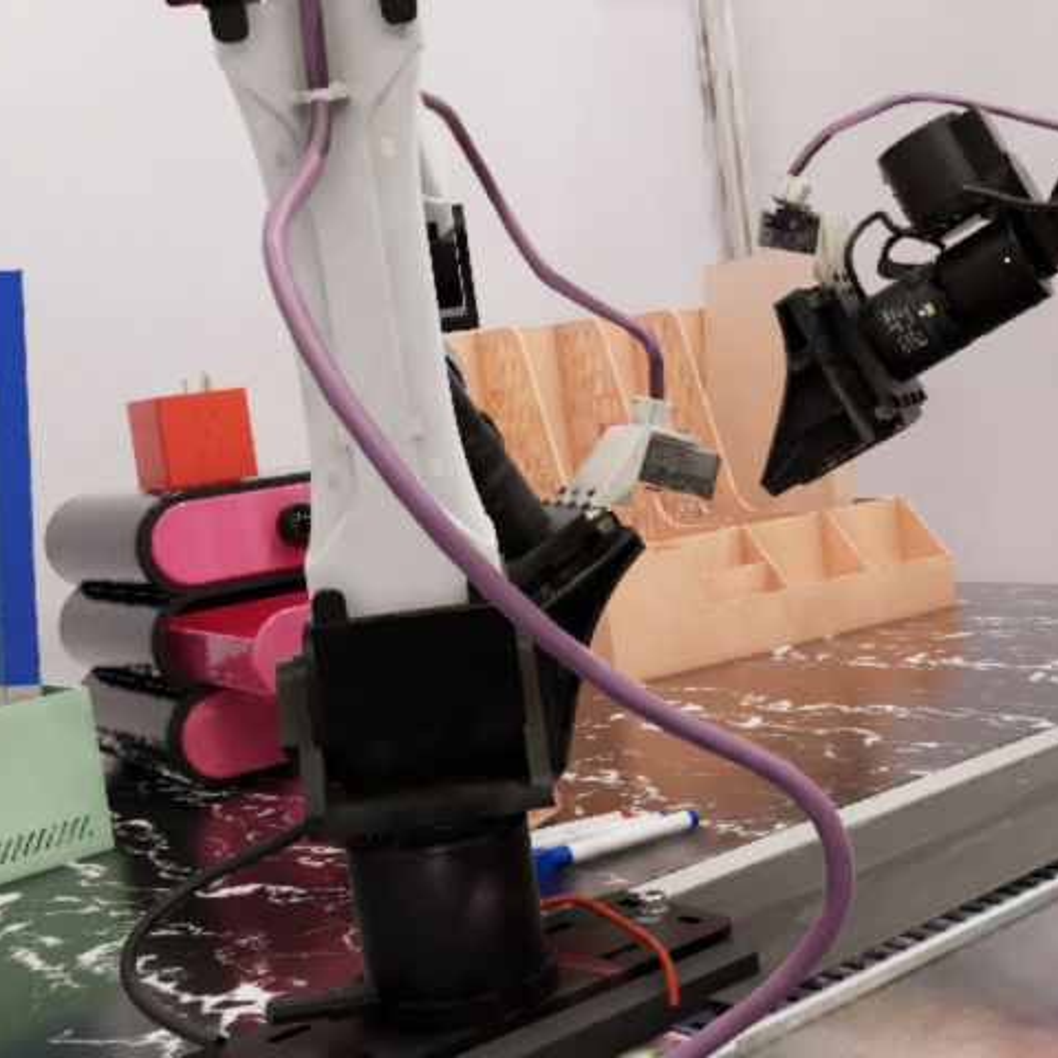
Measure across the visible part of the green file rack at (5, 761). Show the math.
Physical size ~ 9.0 cm
Edge pixels: (0, 707), (28, 874)
Size in the image = sqrt((28 - 0)**2 + (874 - 707)**2) = 169 px
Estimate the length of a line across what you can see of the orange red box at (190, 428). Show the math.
Physical size ~ 7.8 cm
Edge pixels: (132, 437), (250, 419)
Size in the image = sqrt((250 - 132)**2 + (437 - 419)**2) = 119 px
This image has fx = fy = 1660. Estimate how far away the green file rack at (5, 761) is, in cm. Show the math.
Distance = focal length * physical size / size in the image = 1660 * 9.0 / 169 = 88.4 cm
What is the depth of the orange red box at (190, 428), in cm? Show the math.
Distance = focal length * physical size / size in the image = 1660 * 7.8 / 119 = 108.8 cm
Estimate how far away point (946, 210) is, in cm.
97.2
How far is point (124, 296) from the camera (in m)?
1.328
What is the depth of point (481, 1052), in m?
0.527
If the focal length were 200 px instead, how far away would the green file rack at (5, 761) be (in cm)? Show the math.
Distance = focal length * physical size / size in the image = 200 * 9.0 / 169 = 10.7 cm
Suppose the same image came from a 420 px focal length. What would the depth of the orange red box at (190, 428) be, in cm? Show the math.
Distance = focal length * physical size / size in the image = 420 * 7.8 / 119 = 27.5 cm
